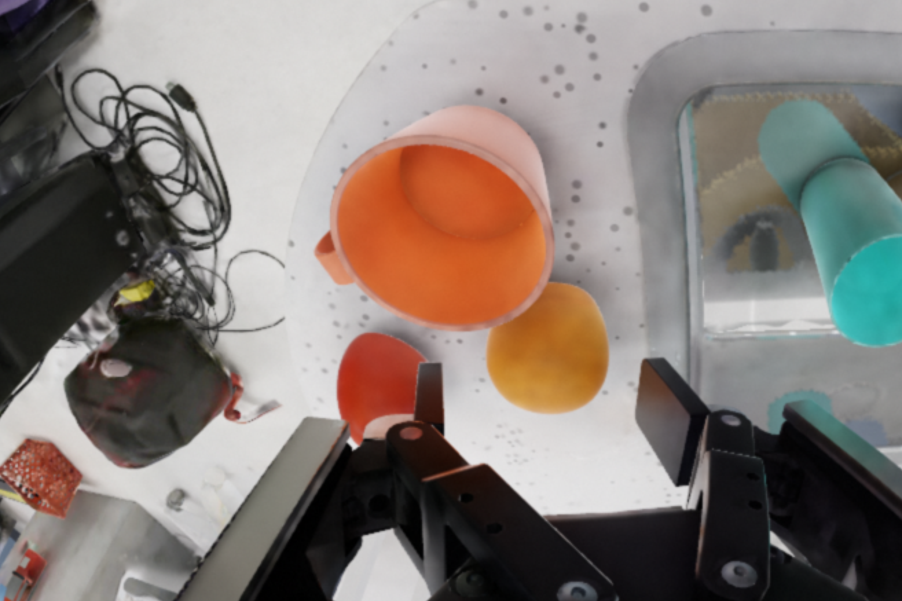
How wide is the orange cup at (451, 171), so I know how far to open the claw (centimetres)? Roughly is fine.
The orange cup at (451, 171): about 5 cm.
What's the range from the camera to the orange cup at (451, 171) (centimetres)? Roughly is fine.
17 cm or so.
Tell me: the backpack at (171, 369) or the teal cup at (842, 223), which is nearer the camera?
Closer: the teal cup
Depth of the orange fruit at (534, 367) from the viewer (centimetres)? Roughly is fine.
Depth: 17 cm.
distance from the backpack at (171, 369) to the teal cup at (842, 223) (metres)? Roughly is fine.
Close to 1.10 m.
